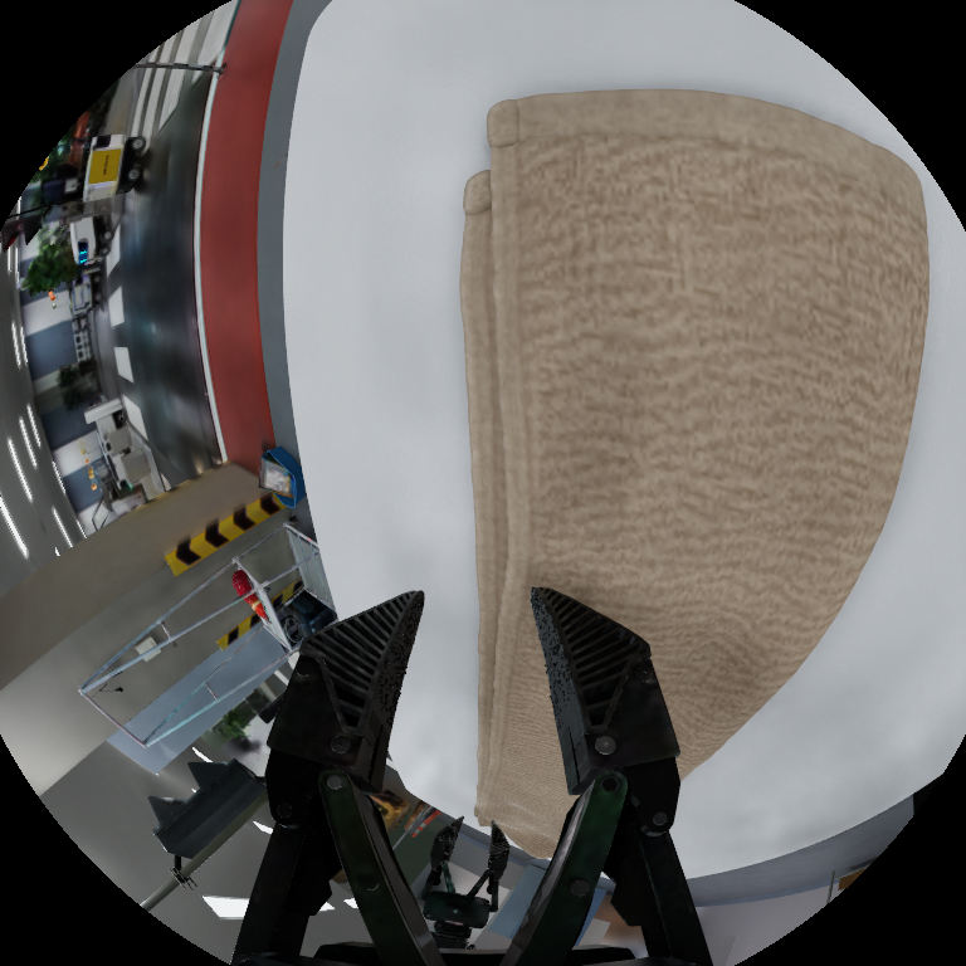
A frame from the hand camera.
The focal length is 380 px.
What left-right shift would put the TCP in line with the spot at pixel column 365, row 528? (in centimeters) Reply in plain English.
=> Centering the tool tip on the spot at pixel column 365, row 528 calls for a sideways translation of 7 centimeters left.
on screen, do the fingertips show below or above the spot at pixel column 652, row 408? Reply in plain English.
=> The fingertips appear below the spot at pixel column 652, row 408 in the image.
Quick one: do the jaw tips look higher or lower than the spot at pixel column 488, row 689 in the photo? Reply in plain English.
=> The jaw tips are higher in the photo.
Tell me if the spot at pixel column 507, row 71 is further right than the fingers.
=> Yes.
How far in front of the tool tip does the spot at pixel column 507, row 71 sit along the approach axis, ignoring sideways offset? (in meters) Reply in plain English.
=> Along where the gripper points, the separation between its tips and the spot at pixel column 507, row 71 is 0.03 meters.
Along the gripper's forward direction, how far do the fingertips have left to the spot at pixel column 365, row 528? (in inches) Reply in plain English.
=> Moving straight along its axis, the tool tip reaches the level of the spot at pixel column 365, row 528 after 3 inches.
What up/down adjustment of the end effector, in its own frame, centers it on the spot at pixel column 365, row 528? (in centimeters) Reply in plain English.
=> The up/down offset of the spot at pixel column 365, row 528 from the tool axis, in the gripper's own frame, is 3 centimeters down.
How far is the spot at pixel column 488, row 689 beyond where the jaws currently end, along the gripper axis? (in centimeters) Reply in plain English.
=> Only counting the approach direction, the spot at pixel column 488, row 689 is forward of the fingertip plane by 3 centimeters.
